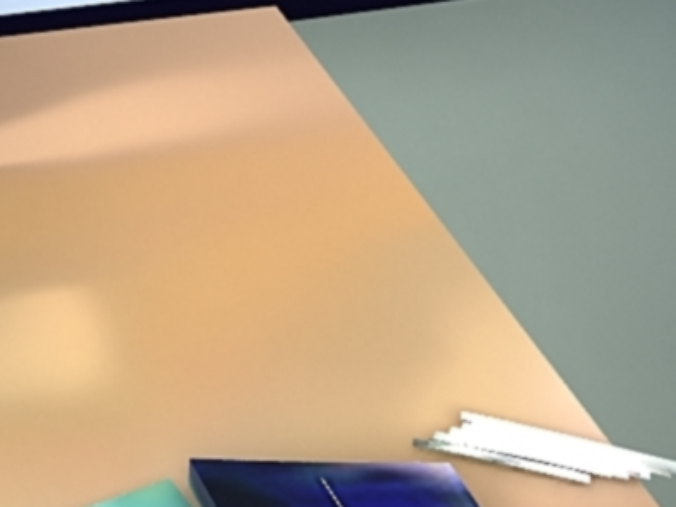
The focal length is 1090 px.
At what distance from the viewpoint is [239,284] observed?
107.7cm

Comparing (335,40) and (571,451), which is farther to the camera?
(335,40)

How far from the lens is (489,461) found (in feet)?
3.125

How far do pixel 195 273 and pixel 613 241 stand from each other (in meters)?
1.516

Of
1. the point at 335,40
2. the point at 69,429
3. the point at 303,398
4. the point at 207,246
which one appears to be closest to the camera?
the point at 69,429

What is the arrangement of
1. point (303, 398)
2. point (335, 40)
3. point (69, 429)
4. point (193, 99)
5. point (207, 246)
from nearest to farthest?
point (69, 429), point (303, 398), point (207, 246), point (193, 99), point (335, 40)

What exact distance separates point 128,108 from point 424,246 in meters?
0.387

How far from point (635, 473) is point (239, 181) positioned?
0.520 metres

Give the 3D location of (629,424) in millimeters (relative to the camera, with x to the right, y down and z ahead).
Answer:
(538, 316, 2004)

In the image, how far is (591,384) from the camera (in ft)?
6.778

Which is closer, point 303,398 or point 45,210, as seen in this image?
point 303,398

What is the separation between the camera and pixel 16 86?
4.169 feet

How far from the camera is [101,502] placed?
0.863 meters

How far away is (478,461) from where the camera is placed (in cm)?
95.1

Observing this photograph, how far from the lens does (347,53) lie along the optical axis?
111.04 inches

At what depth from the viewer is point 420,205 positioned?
1207mm

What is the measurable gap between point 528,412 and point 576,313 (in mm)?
1246

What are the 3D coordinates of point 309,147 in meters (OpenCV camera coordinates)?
(-0.033, -0.121, 1.259)

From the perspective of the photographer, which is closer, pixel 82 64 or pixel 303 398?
pixel 303 398

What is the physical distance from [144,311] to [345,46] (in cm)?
191.6

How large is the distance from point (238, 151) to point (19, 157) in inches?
9.40

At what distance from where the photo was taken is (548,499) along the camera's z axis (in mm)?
931

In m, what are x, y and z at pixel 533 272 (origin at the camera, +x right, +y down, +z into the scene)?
(0.409, 0.040, 2.285)
